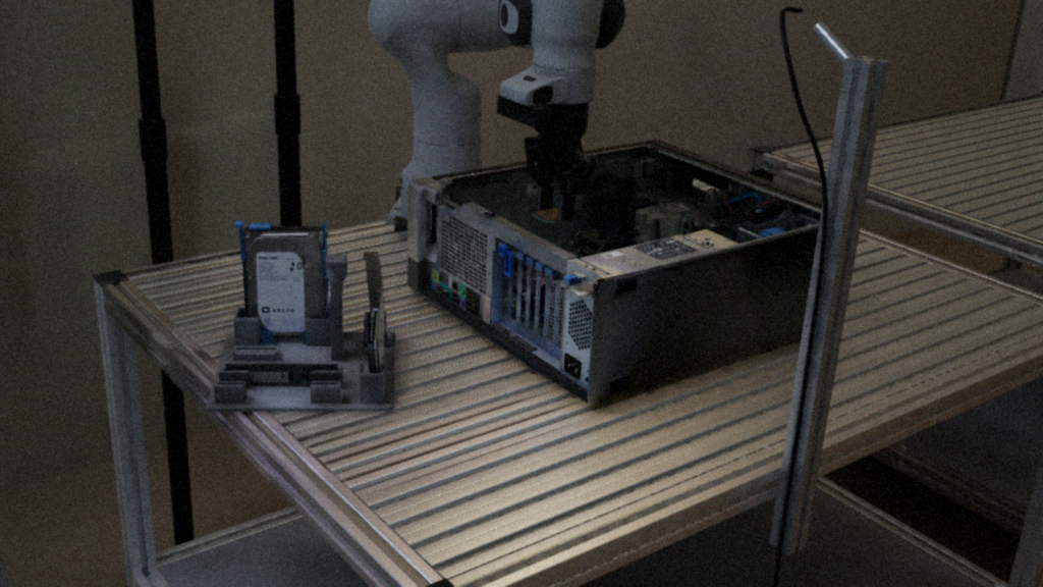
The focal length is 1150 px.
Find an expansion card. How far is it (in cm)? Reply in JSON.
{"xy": [373, 344], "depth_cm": 133.9}
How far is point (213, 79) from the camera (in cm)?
228.8
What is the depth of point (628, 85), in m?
2.975
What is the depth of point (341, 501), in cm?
118.5
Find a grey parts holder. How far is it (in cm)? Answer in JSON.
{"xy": [228, 385], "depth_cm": 133.4}
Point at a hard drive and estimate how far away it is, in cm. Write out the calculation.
Position in the image: (272, 285)
Edges: (281, 226), (283, 336)
Size in the image = sqrt((283 - 281)^2 + (336 - 226)^2) = 110 px
Physical size: about 14.7 cm
Distance = focal length * physical size / size in the image = 1150 * 14.7 / 110 = 153.7 cm
